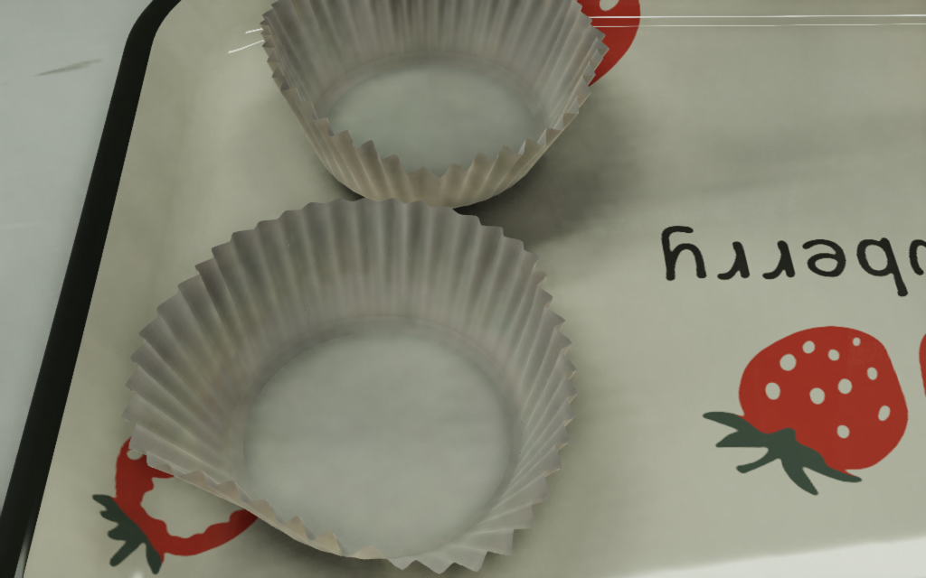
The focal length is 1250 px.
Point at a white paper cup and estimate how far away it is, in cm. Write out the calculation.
Pixel: (386, 444)
Edge pixels: (161, 304), (569, 440)
Span in pixels = √((569 − 161)² + (440 − 304)²) = 430 px
Actual span ≈ 7.6 cm
Depth = focal length × actual span / span in pixels = 1250 × 7.6 / 430 = 22.1 cm
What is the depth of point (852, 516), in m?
0.23
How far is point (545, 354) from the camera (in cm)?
22.6
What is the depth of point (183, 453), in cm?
21.8
